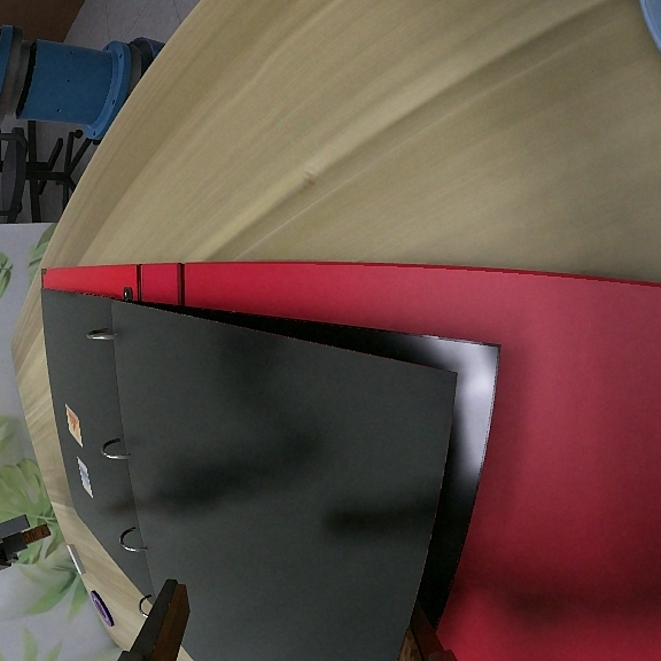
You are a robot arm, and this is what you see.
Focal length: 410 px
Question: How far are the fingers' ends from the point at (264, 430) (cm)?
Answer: 6.2

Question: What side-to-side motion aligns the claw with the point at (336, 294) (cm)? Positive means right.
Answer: +1.8

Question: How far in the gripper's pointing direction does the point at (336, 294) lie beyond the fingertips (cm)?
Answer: 3.4

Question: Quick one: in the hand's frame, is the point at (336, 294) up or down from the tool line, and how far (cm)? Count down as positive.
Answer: -10.2

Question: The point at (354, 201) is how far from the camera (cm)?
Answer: 13.7

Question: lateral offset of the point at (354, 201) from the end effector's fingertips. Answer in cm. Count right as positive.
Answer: +2.4

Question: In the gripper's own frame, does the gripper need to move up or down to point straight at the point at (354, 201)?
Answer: up

